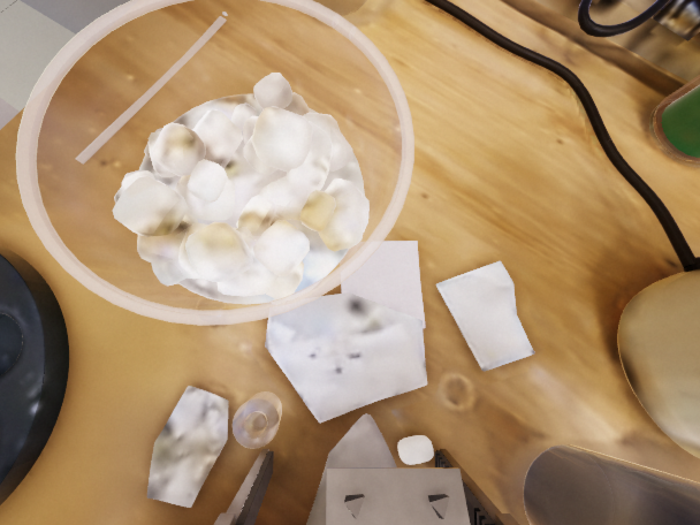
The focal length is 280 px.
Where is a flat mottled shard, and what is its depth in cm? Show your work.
Pixel: (203, 441)
Edge pixels: (160, 434), (214, 463)
Size in the image = √((214 − 160)² + (463 − 434)²) = 61 px
Real size ≈ 3.5 cm
Distance from the camera = focal length × real size / size in the image = 280 × 3.5 / 61 = 16.1 cm
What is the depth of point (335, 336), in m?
0.17
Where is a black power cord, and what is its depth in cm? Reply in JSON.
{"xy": [667, 219], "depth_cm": 18.9}
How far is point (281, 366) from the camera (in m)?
0.17
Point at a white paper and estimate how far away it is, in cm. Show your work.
Pixel: (484, 312)
Edge pixels: (470, 271), (504, 364)
Size in the image = √((504 − 470)² + (364 − 271)²) = 99 px
Real size ≈ 6.3 cm
Distance from the camera = focal length × real size / size in the image = 280 × 6.3 / 99 = 17.8 cm
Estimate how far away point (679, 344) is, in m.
0.15
